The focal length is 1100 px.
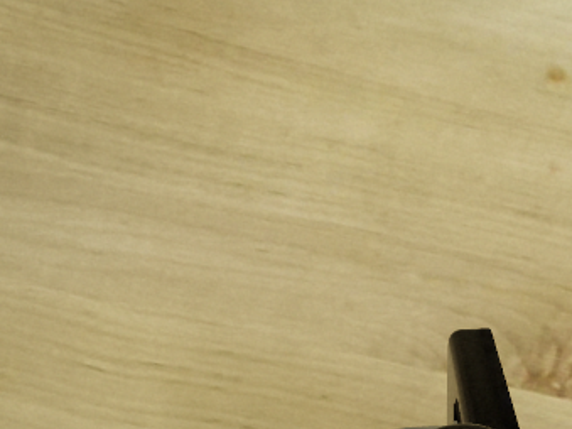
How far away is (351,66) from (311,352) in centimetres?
10.0

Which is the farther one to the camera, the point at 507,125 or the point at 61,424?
the point at 61,424

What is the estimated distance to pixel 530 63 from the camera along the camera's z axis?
0.365m

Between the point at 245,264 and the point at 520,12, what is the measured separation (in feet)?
0.418

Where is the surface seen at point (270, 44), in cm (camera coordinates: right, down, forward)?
(-0.5, -5.8, 37.9)

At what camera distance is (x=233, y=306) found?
387 millimetres

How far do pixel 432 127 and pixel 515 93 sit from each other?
30 millimetres

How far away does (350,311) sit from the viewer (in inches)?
14.98

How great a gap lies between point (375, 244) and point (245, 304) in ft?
0.165

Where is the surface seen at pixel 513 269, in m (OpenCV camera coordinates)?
(0.078, 0.019, 0.370)

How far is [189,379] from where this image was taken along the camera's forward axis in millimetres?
391

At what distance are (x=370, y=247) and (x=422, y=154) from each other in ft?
0.120

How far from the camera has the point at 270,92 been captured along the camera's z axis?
38.0 cm

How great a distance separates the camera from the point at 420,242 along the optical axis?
0.375 m

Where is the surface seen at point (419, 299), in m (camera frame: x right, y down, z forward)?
(0.046, 0.029, 0.376)

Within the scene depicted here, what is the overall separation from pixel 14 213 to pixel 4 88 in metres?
0.044

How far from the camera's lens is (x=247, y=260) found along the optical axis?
15.17 inches

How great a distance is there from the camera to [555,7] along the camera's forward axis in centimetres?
36.3

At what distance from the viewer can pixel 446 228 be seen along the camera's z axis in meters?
0.373
